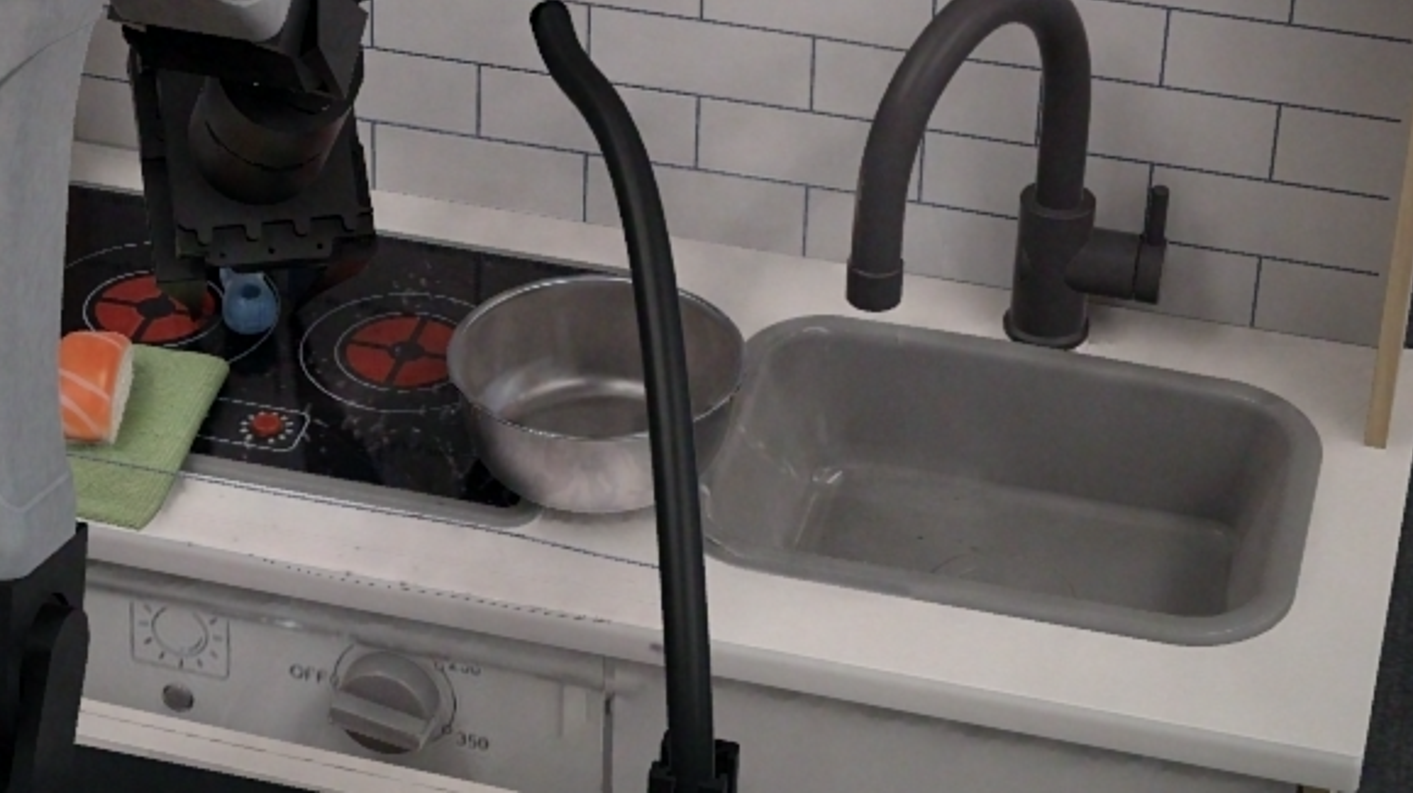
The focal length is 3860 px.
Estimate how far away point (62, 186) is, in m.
1.217
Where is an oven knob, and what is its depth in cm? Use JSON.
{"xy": [391, 708], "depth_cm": 152.5}
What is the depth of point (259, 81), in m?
1.416
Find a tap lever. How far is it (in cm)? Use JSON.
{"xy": [1153, 250], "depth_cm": 161.3}
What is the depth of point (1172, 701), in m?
1.438
